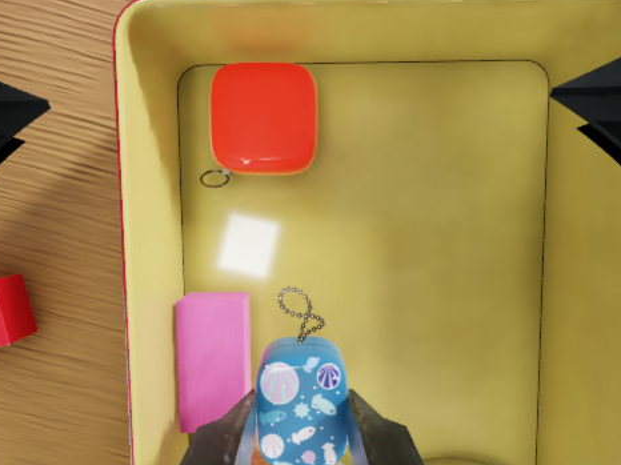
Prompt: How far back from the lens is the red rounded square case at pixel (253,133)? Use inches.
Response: 6.1 in

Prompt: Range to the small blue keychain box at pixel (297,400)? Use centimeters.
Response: 12.0 cm

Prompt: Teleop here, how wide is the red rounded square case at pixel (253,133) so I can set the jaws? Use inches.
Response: 1.8 in

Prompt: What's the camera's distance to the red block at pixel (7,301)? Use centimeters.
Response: 16.8 cm

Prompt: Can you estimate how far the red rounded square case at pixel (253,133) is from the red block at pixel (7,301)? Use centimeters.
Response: 13.7 cm

